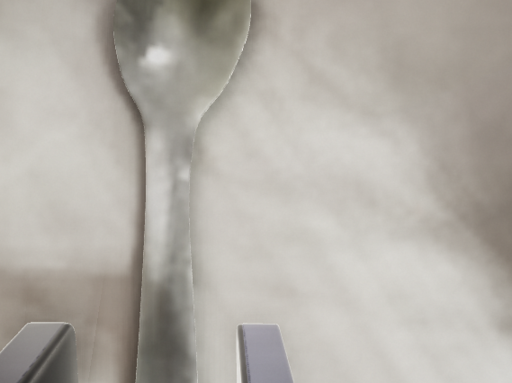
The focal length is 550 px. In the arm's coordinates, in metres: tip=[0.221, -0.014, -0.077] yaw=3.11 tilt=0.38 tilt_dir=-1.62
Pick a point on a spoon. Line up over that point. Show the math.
Spoon: pixel (159, 46)
Going straight down, the gripper lands at: (167, 366)
Error right in the picture ≈ -0.003 m
Error up in the picture ≈ 0.070 m
Picture right, in the arm's axes = (cos(yaw), sin(yaw)) = (cos(3.11), sin(3.11)) = (-1.000, 0.032)
Picture up, in the arm's axes = (-sin(yaw), cos(yaw)) = (-0.032, -1.000)
Move = error right × picture right + error up × picture up = -0.003 × (-1.000, 0.032) + 0.070 × (-0.032, -1.000) = (0.001, -0.070) m
Target = tip + move = (0.221, -0.014) + (0.001, -0.070) = (0.222, -0.084) m
Length of the move = √(0.001² + (-0.070)²) = 0.070 m
Lined up already (within 0.02 m)? 0.070 ≥ 0.02, so no
